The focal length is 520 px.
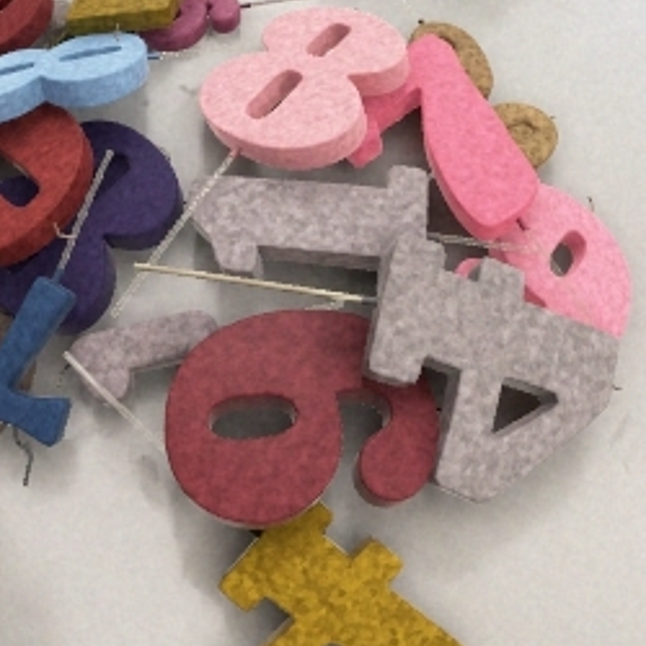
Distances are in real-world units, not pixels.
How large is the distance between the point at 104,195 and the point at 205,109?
0.05 m

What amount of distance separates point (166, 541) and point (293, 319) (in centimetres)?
7.6

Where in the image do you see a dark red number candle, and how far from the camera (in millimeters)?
[264,476], 124 millimeters

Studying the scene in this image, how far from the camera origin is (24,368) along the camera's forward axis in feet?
0.45

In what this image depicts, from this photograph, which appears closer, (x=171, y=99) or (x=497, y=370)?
(x=497, y=370)

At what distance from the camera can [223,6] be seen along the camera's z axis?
0.626 feet

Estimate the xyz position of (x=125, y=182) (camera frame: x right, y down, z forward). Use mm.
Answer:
(-64, -47, 159)

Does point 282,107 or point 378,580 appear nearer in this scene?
point 378,580

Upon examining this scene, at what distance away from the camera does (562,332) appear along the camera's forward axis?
139 mm

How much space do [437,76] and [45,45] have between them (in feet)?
0.54

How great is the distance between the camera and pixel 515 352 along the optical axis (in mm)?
136

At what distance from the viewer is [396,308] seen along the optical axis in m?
0.14

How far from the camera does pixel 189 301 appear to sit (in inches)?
6.39

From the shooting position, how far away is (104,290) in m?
0.15

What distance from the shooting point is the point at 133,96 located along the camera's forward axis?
0.610 ft

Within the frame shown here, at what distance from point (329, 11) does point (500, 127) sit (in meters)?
0.08

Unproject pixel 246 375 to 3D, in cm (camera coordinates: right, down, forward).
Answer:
(-2.0, 1.4, 13.8)

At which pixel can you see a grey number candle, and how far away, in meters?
(577, 383), 0.136 meters

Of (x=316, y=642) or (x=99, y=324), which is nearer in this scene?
(x=316, y=642)
